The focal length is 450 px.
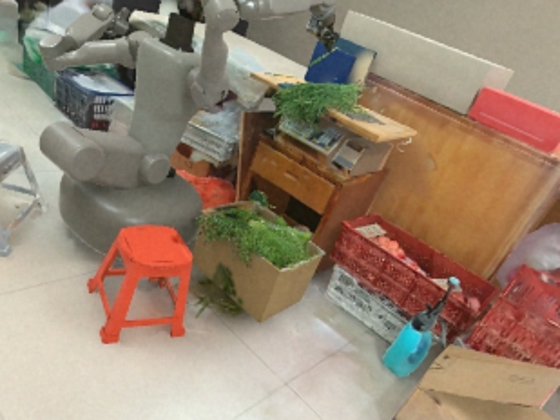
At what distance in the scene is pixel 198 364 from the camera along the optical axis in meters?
1.493

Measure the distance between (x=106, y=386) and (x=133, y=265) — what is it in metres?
0.378

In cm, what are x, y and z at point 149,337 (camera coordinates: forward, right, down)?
(152.4, -45.8, 44.8)

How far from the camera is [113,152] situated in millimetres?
1667

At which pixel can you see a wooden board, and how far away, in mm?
[381,133], 1794 mm

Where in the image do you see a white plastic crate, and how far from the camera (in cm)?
(392, 321), 192.5 cm

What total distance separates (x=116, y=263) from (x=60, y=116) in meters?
1.540

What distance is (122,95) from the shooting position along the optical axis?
110.68 inches

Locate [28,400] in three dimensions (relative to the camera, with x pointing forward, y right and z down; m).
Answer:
(1.171, -0.698, 0.529)

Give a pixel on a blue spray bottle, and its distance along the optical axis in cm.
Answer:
[410, 359], 174.5 cm

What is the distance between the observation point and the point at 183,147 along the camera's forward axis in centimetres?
254.1

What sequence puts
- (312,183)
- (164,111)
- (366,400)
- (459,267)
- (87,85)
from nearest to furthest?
(366,400) < (164,111) < (312,183) < (459,267) < (87,85)

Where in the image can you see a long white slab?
(432, 60)

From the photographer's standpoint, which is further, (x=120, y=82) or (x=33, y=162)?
(x=120, y=82)

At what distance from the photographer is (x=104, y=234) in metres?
1.706

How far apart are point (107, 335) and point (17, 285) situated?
1.304 feet

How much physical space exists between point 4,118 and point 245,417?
2.276 metres

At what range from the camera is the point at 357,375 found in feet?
5.643

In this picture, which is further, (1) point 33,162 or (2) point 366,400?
(1) point 33,162

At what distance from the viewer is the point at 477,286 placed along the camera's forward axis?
6.682ft

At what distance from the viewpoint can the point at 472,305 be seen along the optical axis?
6.759 feet
